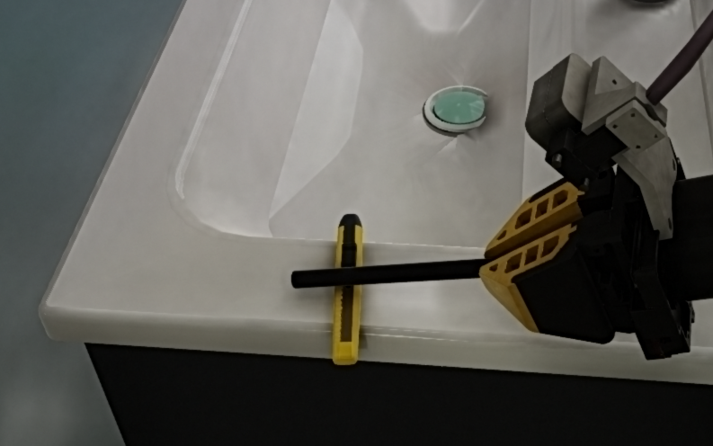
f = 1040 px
Input: Find the distance between the spot at column 604, row 36 and the camera. [cm] Number only.
Output: 74.0
Input: What's the distance to the black pen at column 319, row 280 from the camera position? [cm] Number only.
Output: 56.7
Input: What's the distance from my viewpoint to the spot at column 710, row 156? [cm] Number only.
Output: 64.0
